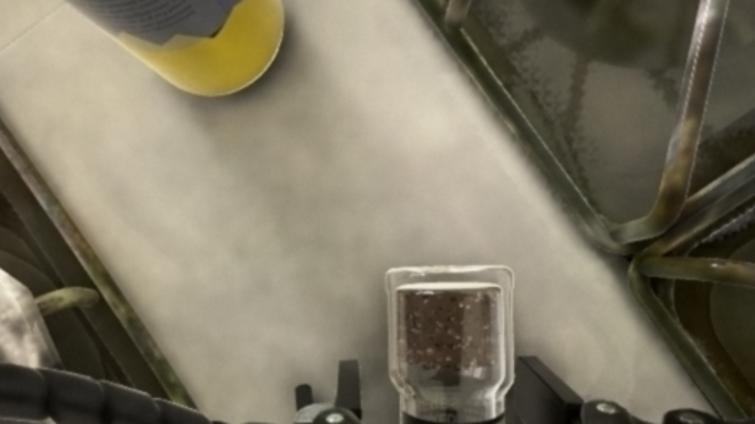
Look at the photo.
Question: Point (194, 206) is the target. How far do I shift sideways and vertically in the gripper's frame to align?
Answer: 93 millimeters left, then 61 millimeters up.

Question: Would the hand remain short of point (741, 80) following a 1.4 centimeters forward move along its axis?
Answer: Yes.

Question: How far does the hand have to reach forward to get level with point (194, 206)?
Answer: 33 millimeters.

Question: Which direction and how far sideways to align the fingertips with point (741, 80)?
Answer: 135 millimeters right.

